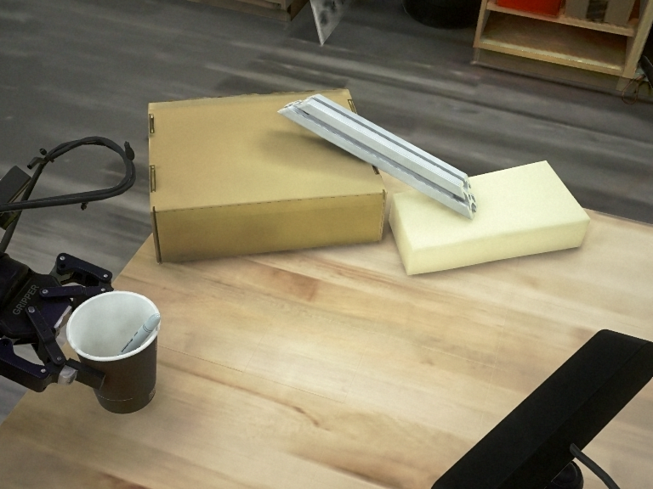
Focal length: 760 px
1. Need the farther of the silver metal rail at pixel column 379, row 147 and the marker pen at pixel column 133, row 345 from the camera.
the silver metal rail
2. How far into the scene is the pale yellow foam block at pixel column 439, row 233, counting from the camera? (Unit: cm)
98.1 cm
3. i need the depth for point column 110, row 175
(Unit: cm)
251.4 cm
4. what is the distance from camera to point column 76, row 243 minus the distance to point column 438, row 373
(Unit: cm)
139.0 cm
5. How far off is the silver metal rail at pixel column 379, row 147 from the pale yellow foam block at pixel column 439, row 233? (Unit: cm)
13.8 cm
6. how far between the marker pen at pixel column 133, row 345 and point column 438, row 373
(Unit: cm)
35.2 cm
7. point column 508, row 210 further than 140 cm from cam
no
